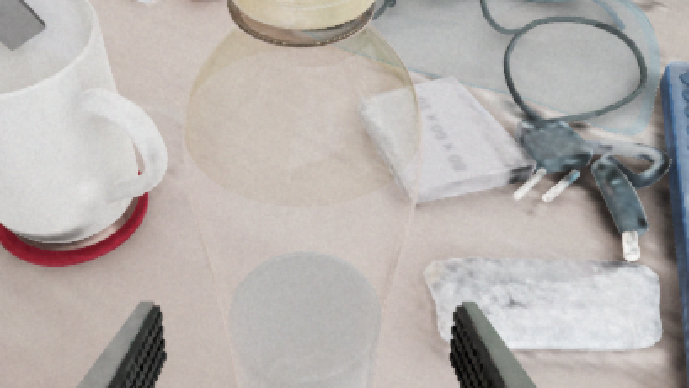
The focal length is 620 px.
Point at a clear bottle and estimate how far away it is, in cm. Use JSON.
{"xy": [314, 196], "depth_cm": 13.4}
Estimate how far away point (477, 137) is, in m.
0.38
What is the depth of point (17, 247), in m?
0.34
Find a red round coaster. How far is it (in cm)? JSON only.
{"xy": [96, 250], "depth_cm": 34.3}
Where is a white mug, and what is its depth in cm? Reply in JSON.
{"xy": [69, 140], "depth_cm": 28.1}
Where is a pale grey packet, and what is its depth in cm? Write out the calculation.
Position in the image: (536, 294)
Endpoints: (434, 301), (658, 306)
Span in the image = √((658 − 434)² + (306 − 301)²) = 224 px
Physical span ≈ 11.3 cm
Depth = focal length × physical span / span in the image = 620 × 11.3 / 224 = 31.3 cm
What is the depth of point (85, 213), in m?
0.32
